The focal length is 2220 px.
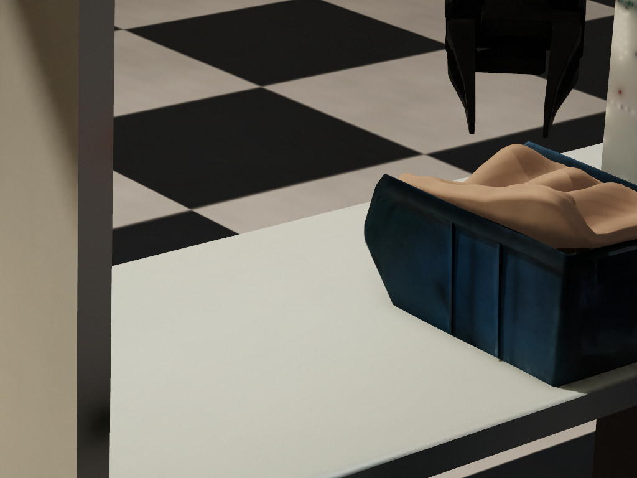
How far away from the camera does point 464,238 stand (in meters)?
1.156

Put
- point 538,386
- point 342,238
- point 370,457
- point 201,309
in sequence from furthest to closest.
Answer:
point 342,238 > point 201,309 > point 538,386 > point 370,457

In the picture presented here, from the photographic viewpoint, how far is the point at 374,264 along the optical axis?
1.278 metres

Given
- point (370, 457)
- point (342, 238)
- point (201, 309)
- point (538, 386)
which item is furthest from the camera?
point (342, 238)

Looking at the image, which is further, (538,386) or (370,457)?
(538,386)

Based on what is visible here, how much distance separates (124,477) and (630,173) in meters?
0.369

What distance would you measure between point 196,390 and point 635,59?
31.1 cm

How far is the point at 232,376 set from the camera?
3.707 feet

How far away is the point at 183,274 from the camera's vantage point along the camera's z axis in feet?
4.128

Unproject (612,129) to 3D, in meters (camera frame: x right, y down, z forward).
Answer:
(0.164, -0.061, 1.240)

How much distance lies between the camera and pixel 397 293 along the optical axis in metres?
1.216

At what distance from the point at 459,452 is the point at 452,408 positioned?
3.3cm

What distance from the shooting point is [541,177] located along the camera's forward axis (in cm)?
116.8

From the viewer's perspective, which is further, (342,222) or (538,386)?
(342,222)

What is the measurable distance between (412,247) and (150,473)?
0.235m

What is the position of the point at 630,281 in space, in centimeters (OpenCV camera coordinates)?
(15.9, 2.2, 112.8)

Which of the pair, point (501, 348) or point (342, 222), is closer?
point (501, 348)

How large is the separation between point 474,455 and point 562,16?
58.8 cm

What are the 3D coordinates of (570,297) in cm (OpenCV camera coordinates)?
(12.6, 2.9, 110.4)

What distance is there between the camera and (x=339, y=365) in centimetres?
114.5

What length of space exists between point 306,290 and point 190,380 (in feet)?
0.445

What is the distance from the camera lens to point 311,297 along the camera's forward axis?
1230 mm

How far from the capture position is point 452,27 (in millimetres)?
1594
